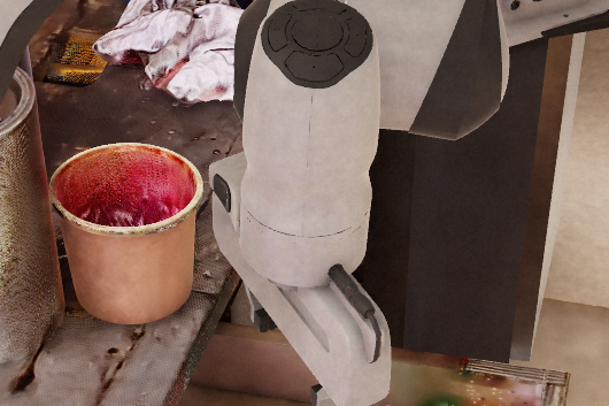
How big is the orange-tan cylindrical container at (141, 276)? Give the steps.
True size ≈ 14.8 cm
Edge pixels: (113, 143), (161, 318)
Apparent size = √((161 − 113)² + (318 − 143)²) = 181 px
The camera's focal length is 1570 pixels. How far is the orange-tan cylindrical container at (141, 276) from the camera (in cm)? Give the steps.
Depth = focal length × true size / apparent size = 1570 × 14.8 / 181 = 128.4 cm
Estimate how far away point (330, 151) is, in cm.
97.4
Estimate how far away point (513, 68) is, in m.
1.620
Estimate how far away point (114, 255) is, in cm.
121.1
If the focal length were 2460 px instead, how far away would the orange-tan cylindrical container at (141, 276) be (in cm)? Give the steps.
Depth = focal length × true size / apparent size = 2460 × 14.8 / 181 = 201.1 cm
